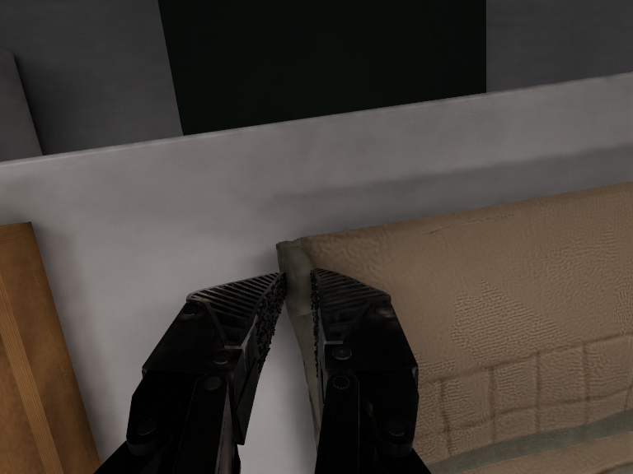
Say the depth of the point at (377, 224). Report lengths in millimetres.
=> Roughly 181 millimetres.
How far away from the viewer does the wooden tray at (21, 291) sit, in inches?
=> It's roughly 5.9 inches from the lens.
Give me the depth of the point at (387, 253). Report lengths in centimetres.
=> 15.5 centimetres, roughly.
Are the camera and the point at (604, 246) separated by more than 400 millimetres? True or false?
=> false
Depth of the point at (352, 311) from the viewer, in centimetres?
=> Around 10.2 centimetres.
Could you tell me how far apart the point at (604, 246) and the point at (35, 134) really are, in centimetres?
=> 115.6 centimetres
